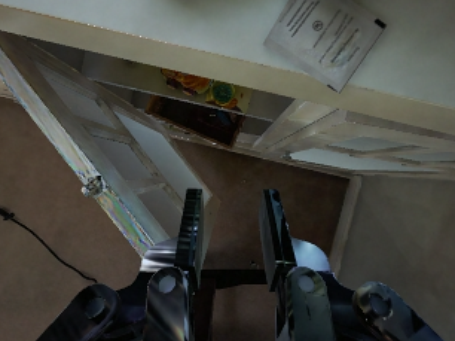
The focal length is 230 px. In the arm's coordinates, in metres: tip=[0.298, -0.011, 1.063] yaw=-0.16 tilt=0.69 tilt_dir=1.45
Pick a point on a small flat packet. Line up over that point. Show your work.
Small flat packet: at (339, 48)
Going straight down, the gripper lands at: (231, 169)
Offset right in the picture ≈ 0.085 m
Offset up in the picture ≈ 0.109 m
Picture right, in the arm's axes = (cos(yaw), sin(yaw)) = (cos(-0.16), sin(-0.16)) = (0.987, -0.159)
Picture up, in the arm's axes = (-sin(yaw), cos(yaw)) = (0.159, 0.987)
Move = offset right × picture right + offset up × picture up = 0.085 × (0.987, -0.159) + 0.109 × (0.159, 0.987) = (0.101, 0.094) m
New position = tip + move = (0.298, -0.011) + (0.101, 0.094) = (0.399, 0.083) m
Length of the move = √(0.101² + 0.094²) = 0.138 m
Lined up before moving (within 0.02 m)? 0.138 ≥ 0.02, so no
